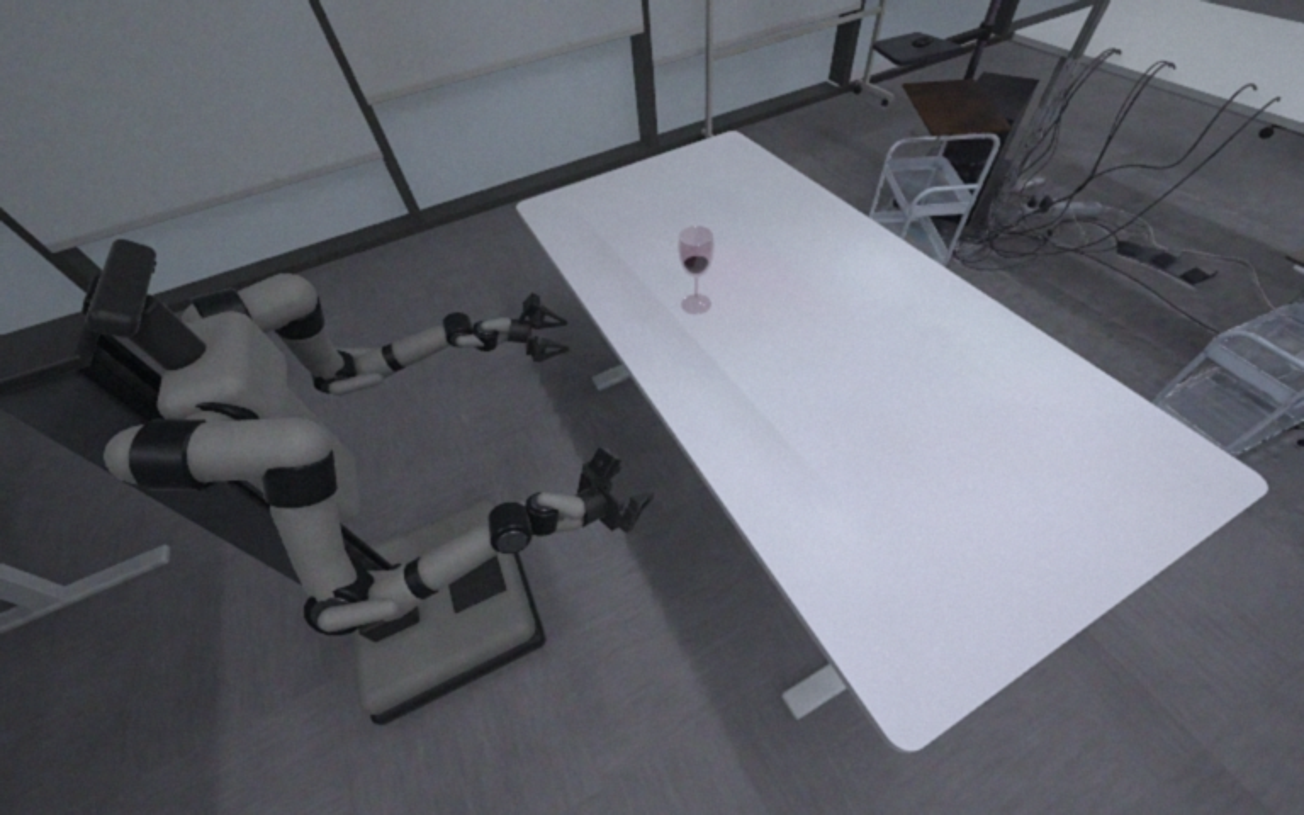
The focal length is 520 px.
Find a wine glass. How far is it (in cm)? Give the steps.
Position in the image: (691, 250)
Endpoints: (696, 226), (696, 314)
Span in the image = 314 - 226 = 88 px
Actual span ≈ 20.4 cm
Depth = focal length · actual span / span in the image = 520 · 20.4 / 88 = 120.5 cm
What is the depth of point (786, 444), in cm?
101.3
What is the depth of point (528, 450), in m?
2.005
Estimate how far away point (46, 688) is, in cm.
159.7
